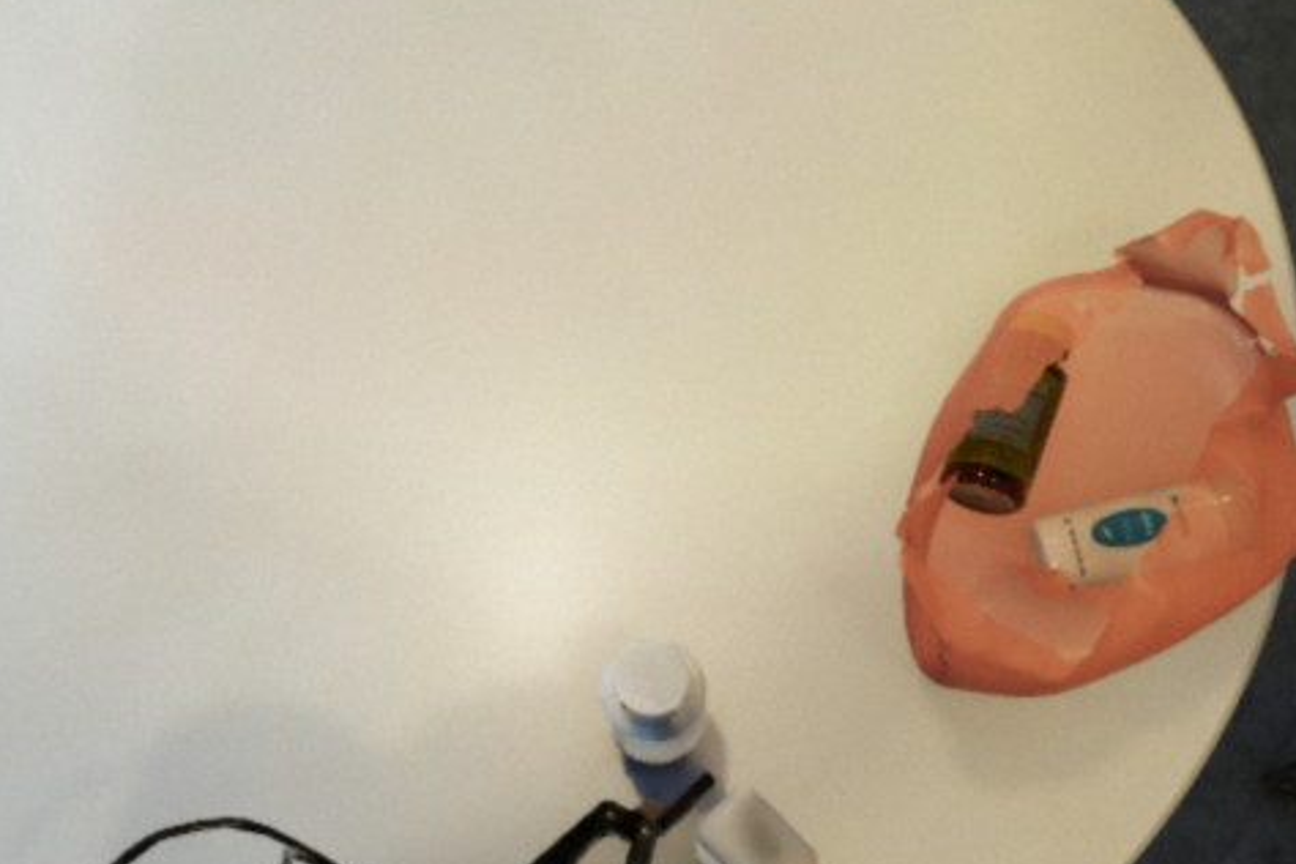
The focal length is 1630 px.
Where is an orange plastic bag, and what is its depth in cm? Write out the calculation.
Position in the image: (1237, 466)
Edges: (1017, 297), (1178, 643)
Span in the image = √((1178 − 1017)² + (643 − 297)²) = 382 px
Physical span ≈ 19.6 cm
Depth = focal length × physical span / span in the image = 1630 × 19.6 / 382 = 83.6 cm
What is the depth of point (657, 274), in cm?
98.2
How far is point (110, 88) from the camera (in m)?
1.055
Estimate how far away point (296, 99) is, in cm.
103.8
